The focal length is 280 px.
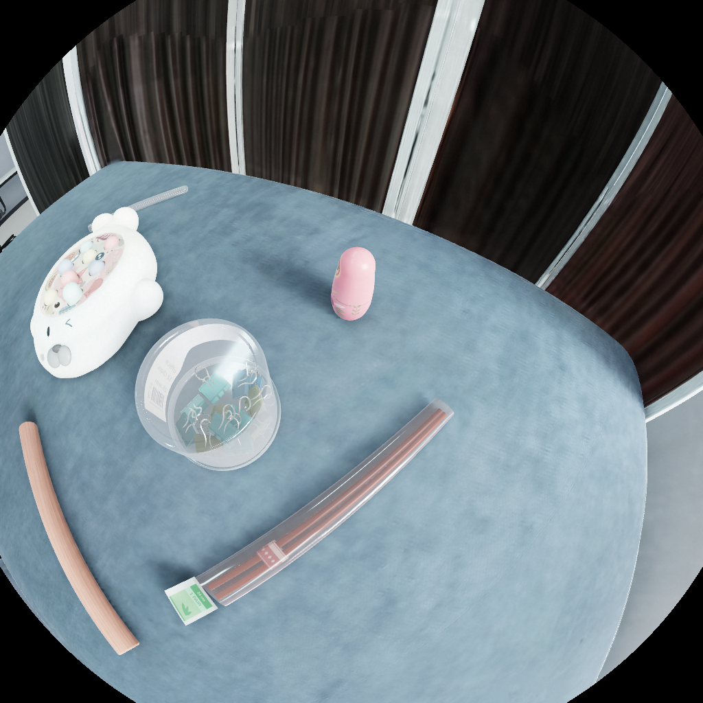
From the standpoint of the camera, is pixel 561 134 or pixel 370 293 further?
pixel 561 134

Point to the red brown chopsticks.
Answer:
[250,559]

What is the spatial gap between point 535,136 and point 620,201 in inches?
11.88

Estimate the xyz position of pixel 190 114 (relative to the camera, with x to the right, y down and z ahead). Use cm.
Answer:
(-41.0, -60.4, 46.0)

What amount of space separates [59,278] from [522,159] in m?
0.732

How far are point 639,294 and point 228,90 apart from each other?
98.3 cm

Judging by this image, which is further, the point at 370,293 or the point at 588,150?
the point at 588,150

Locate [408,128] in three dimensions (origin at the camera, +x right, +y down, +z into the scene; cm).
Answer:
(8.5, -33.1, 32.4)

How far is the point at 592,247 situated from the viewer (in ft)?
1.570

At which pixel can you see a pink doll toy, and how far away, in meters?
[345,314], 0.262 meters

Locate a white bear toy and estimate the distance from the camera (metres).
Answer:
(84, 302), 0.198 metres

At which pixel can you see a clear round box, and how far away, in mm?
[192,373], 163 mm

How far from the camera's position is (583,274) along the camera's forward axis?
0.511m

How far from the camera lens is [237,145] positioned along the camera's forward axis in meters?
0.564

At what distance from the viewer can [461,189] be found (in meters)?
0.416

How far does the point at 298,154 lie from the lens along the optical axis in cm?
48.5

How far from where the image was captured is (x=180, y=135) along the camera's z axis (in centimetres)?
50.3

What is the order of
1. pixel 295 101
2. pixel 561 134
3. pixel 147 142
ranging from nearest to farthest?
pixel 561 134 < pixel 295 101 < pixel 147 142

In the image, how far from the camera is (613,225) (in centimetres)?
40.3

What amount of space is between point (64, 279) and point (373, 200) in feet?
1.604

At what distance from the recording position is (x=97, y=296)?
0.204 meters
